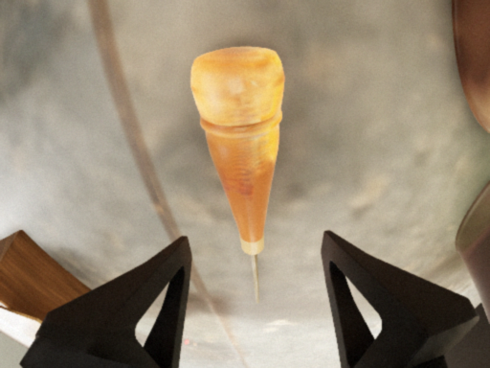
### Find the gripper displacement, left-right and up-down in the camera view, that aligns it with point (30,264).
Left: 23.9 centimeters; down: 8.7 centimeters

### To point the jaws dead-on at point (468,238), how much should they move horizontally and vertically in the gripper frame?
Right: 20.8 centimeters; down: 4.4 centimeters

### For a straight-on approach to point (40,305), what lateral and vertical repositioning does the gripper need first?
Left: 22.7 centimeters; down: 12.2 centimeters

### In the direction the gripper is pointing, how far off is point (30,264)?
3.4 centimeters

